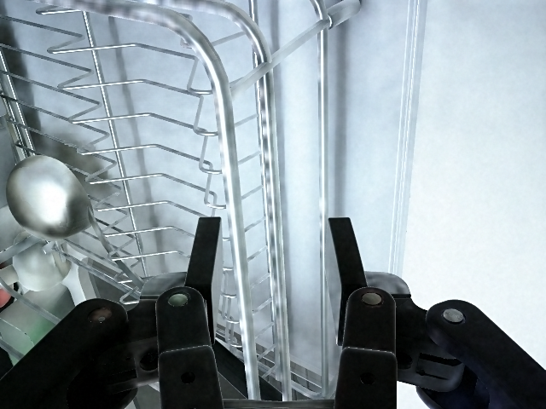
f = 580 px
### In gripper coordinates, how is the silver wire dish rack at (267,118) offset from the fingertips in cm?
left by 0.2, up by 1.7, forward by 6.9

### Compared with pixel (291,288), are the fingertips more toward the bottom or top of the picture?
top

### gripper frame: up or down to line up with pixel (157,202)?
down

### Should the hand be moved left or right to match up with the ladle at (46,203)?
left

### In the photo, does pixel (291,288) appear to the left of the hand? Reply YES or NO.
NO

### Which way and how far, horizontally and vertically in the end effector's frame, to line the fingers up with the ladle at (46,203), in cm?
left by 18.3, down by 12.7

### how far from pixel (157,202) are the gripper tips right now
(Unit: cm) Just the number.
25.0

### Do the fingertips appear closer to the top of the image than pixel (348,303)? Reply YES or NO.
YES

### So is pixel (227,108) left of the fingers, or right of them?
left

